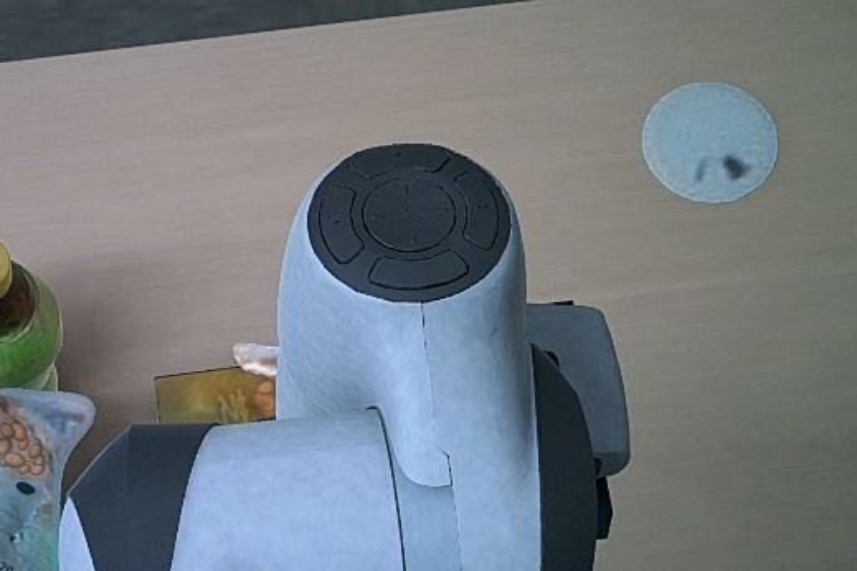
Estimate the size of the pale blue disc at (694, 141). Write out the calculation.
Real span: about 7.2 cm
Edge pixels: (642, 141), (779, 141)
Apparent span = 779 - 642 = 137 px
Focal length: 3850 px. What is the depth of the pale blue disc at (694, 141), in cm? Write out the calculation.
Depth = focal length * real span / apparent span = 3850 * 7.2 / 137 = 202.3 cm
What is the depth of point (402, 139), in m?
2.025
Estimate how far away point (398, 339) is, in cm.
128.6
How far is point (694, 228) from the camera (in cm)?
200.4
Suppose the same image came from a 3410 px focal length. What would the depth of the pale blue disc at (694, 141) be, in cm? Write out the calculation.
Depth = focal length * real span / apparent span = 3410 * 7.2 / 137 = 179.2 cm
